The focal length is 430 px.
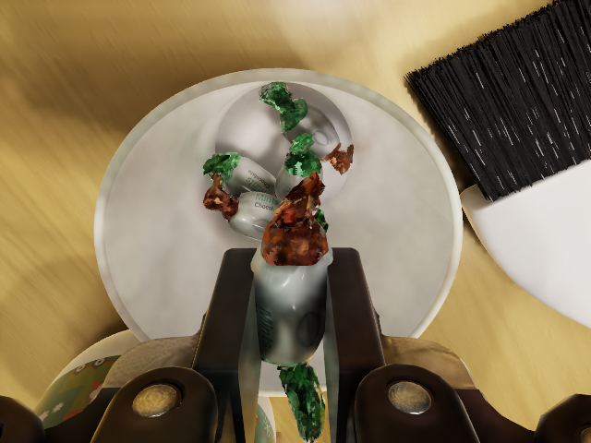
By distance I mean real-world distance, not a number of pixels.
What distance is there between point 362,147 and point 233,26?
0.074 m

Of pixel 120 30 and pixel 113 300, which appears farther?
pixel 120 30

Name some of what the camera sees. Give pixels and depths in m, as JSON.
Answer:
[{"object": "wrapped sweet", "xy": [280, 253], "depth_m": 0.077}]

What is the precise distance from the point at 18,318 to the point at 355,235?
0.195 metres

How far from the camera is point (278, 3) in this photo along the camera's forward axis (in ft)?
0.587

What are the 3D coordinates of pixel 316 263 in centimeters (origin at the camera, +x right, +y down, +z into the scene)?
(0.4, 0.8, 7.8)

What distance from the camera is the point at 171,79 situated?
0.190m

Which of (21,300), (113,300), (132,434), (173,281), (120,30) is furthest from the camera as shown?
(21,300)

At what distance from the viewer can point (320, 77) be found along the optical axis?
0.088 metres

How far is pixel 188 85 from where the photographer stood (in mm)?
191

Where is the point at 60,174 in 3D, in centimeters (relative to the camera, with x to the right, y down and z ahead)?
(-11.2, -2.2, 20.7)

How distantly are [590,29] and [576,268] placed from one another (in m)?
0.105

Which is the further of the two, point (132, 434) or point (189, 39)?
point (189, 39)

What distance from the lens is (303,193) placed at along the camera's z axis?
0.077m

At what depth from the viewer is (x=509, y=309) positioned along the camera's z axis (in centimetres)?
24.2

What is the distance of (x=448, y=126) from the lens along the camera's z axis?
178 millimetres

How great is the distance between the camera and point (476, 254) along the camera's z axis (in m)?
0.227

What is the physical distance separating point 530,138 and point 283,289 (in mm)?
148
